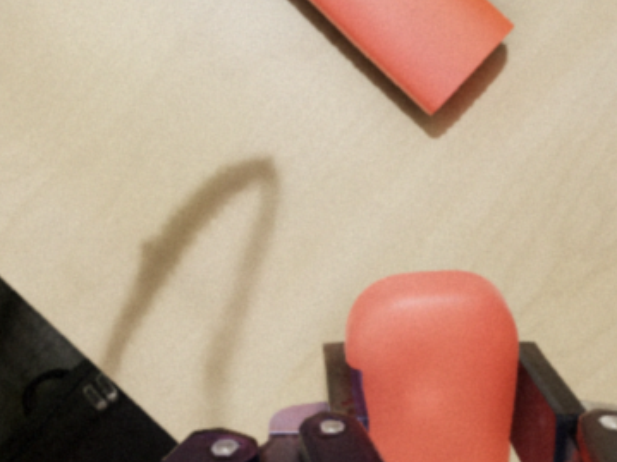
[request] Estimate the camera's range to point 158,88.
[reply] About 25.6 cm from the camera.
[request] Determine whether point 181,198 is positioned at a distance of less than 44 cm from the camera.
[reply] yes
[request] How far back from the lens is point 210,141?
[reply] That's 25.6 cm.
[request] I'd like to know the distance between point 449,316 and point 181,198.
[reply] roughly 14.0 cm
